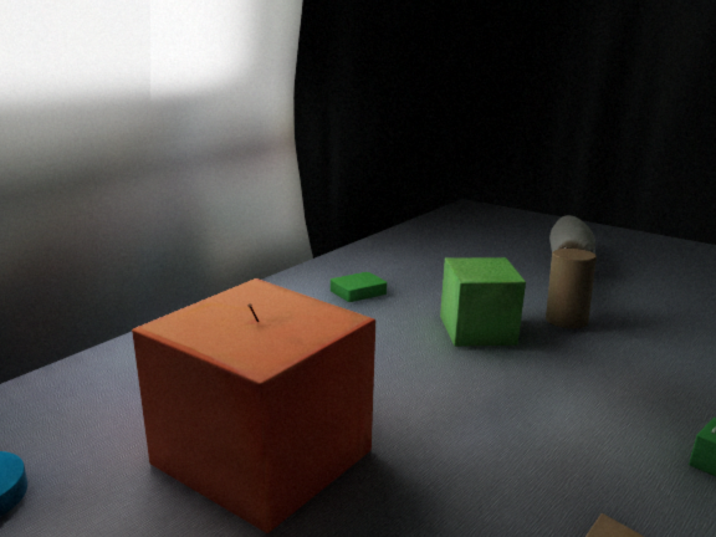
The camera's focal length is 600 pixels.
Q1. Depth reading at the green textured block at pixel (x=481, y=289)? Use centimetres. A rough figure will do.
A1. Approximately 51cm

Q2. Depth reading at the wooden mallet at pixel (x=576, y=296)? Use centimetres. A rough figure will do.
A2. Approximately 56cm

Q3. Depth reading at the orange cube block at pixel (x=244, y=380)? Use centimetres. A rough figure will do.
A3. Approximately 30cm

